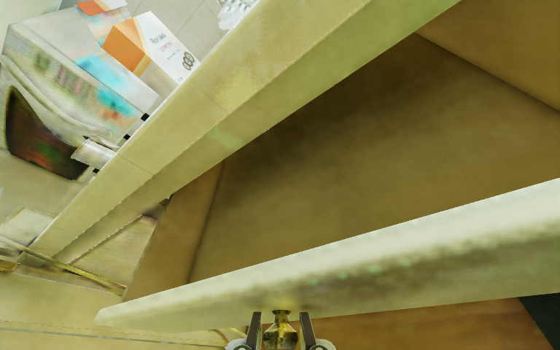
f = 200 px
- Does the camera see point (252, 37) at a greater distance than point (147, 185)?
- no
- From the camera, how far is point (280, 235)?
- ~26.2 centimeters
- Depth estimate for point (1, 269), please.
- ~53.0 centimeters
- Estimate, in the real 3D scene, the distance from point (337, 8) to point (147, 185).
- ~34.0 centimeters
- Determine whether point (369, 144) is positioned at a distance of less than 40 centimeters from the camera.
- yes
- hey which is further back, point (337, 8) or point (119, 39)
- point (119, 39)
- Compute the norm of the vector from point (1, 269) to point (119, 39).
- ~68.7 centimeters
